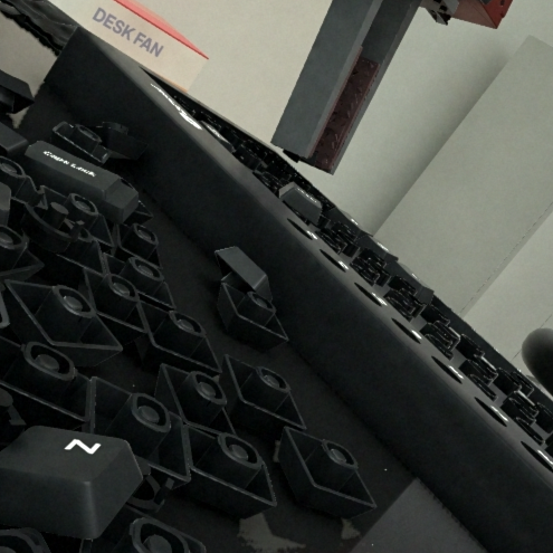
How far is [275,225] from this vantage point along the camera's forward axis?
9.29 inches

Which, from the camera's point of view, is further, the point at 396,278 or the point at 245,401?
the point at 396,278

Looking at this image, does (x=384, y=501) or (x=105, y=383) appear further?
(x=384, y=501)

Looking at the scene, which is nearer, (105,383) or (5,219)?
(105,383)

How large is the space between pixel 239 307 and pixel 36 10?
0.287 metres

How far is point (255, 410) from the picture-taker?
0.522 feet

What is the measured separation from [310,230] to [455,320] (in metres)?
0.117

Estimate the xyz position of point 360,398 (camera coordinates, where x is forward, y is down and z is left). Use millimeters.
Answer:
(212, 33, -23)

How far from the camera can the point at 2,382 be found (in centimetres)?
11.2

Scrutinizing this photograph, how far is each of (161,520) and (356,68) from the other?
290 millimetres

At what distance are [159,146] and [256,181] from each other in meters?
0.035

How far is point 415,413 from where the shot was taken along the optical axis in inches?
8.00

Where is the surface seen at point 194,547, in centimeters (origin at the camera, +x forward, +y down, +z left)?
(10.8, 3.8, 1.1)

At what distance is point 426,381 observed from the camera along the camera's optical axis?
0.203 meters

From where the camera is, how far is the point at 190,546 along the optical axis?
0.108 meters

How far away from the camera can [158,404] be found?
5.01 inches

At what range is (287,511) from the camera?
146 millimetres
